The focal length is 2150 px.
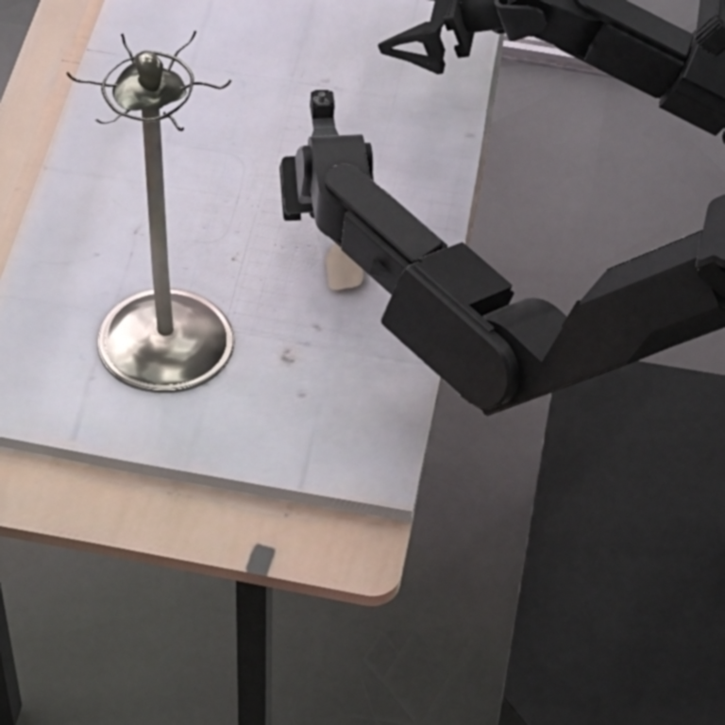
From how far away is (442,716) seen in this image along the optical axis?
282.4 cm

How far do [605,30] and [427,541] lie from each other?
0.844m

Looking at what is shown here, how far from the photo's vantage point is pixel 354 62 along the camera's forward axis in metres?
2.699

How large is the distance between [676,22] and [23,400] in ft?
5.646

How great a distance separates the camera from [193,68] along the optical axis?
8.799 feet

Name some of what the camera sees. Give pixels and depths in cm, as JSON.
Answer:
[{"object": "steel utensil stand", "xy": [153, 334], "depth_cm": 239.0}]

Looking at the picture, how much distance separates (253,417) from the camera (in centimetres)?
235.1

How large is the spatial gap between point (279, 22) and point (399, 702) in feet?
2.951

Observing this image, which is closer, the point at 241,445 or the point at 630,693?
the point at 241,445

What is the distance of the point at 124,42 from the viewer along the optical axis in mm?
2137

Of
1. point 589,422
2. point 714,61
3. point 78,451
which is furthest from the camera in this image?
point 589,422

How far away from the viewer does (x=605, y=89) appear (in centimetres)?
357.2

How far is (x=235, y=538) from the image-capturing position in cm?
227.7

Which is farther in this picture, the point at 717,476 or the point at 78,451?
the point at 717,476

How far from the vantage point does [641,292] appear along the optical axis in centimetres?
201.8

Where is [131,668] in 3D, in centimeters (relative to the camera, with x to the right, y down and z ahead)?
(-30.6, 40.6, 285.4)

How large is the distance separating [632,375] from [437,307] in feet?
2.538

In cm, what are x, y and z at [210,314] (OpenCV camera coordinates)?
(-17.1, -5.4, 243.0)
